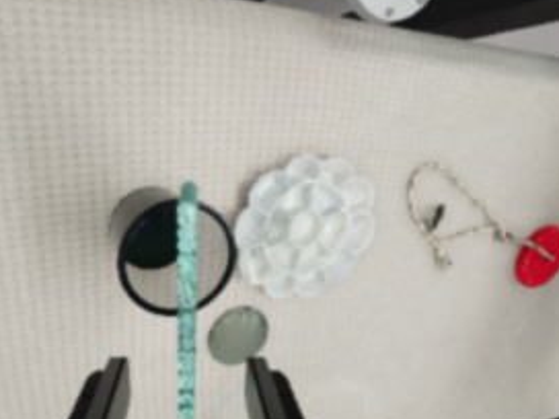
1. What depth would a depth sensor at the camera report for the flower shaped plate @ (290,251)?
[1] 43.1 cm [2] 81.5 cm [3] 12.0 cm [4] 22.7 cm
[1] 43.1 cm
2. What depth does the camera see the green brush @ (183,245) at?
[1] 11.1 cm [2] 16.0 cm
[2] 16.0 cm
3. depth check: the red disc @ (533,270) beyond the spot at pixel (282,247)?
[1] No [2] Yes
[2] Yes
4. Looking at this photo, what's the depth of the spot at pixel (333,251)?
[1] 44.6 cm [2] 84.9 cm
[1] 44.6 cm
